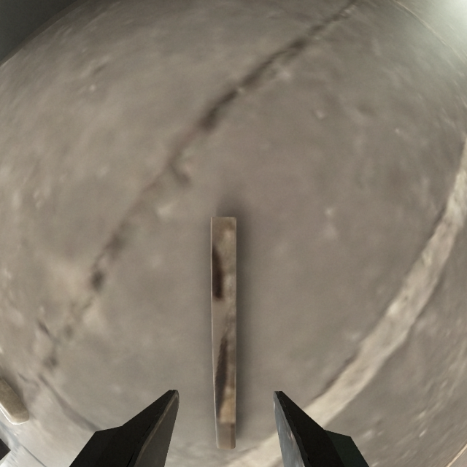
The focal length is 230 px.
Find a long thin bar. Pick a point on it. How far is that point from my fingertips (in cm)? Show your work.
Where the fingertips would meet: pixel (225, 397), depth ≈ 6.7 cm
Long thin bar: pixel (223, 310), depth ≈ 9.7 cm
Forward = object depth - fingertip depth = 9.7 - 6.7 = 3.0 cm
Right of the fingertips ≈ -0.2 cm
Down from the fingertips ≈ -2.4 cm
Total distance = √(forward² + right² + down²) = √(3.0² + (-0.2)² + (-2.4)²) = 3.8 cm
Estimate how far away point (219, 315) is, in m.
0.097
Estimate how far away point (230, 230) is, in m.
0.098
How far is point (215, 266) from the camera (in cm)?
9.8
